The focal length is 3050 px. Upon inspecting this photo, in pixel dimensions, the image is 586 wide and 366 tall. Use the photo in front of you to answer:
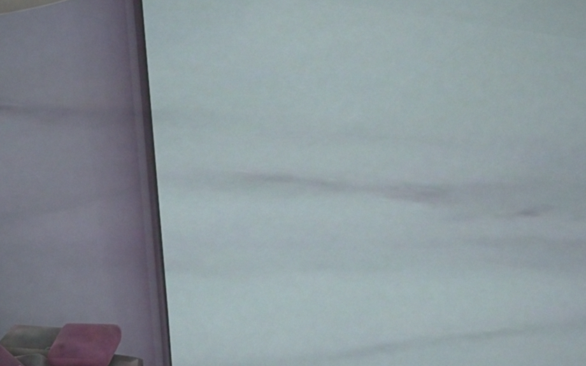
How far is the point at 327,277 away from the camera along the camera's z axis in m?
0.655

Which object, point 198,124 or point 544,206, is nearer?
point 544,206

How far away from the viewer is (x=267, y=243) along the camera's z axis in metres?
0.671

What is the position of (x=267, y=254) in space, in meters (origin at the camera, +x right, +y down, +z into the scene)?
(-0.005, 0.016, 0.666)

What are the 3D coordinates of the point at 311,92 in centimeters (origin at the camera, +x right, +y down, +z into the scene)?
(0.4, -2.2, 74.5)

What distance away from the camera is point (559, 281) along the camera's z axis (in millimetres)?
648

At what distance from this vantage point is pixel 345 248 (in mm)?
667

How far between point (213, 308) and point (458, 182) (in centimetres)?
7.9

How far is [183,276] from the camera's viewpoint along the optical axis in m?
0.659

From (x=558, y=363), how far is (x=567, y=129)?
11.4cm

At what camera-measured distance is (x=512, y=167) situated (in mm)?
701

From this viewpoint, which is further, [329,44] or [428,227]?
[329,44]

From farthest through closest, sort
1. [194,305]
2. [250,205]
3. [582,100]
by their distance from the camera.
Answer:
1. [582,100]
2. [250,205]
3. [194,305]

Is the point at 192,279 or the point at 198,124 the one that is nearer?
the point at 192,279

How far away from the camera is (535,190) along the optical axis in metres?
0.689

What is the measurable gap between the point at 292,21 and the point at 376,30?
0.023 m

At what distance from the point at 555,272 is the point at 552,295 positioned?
1.1cm

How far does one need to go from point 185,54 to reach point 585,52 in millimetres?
101

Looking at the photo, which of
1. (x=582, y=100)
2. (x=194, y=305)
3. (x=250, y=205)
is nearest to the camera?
(x=194, y=305)

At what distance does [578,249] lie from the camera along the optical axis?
662 millimetres

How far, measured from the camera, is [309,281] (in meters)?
0.654

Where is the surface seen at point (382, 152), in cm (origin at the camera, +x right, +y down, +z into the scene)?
(2.1, -0.7, 71.2)

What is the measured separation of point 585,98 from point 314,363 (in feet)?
0.470
